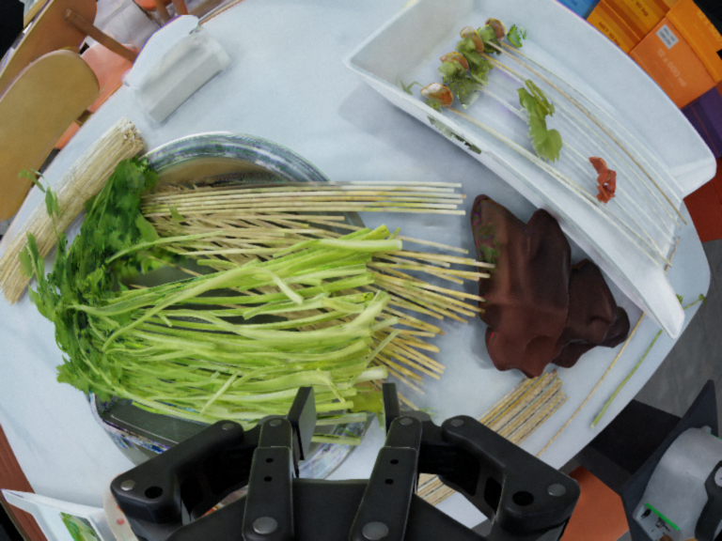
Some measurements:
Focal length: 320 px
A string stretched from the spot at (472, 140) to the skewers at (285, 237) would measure 17.4cm.
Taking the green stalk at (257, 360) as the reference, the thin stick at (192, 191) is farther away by 6.9cm.
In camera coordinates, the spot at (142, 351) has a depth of 22.2cm.
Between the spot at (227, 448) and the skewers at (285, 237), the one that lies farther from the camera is the skewers at (285, 237).
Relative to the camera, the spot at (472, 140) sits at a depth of 20.5cm.
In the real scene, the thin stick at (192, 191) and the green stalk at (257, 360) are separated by 18.9cm, point to point.
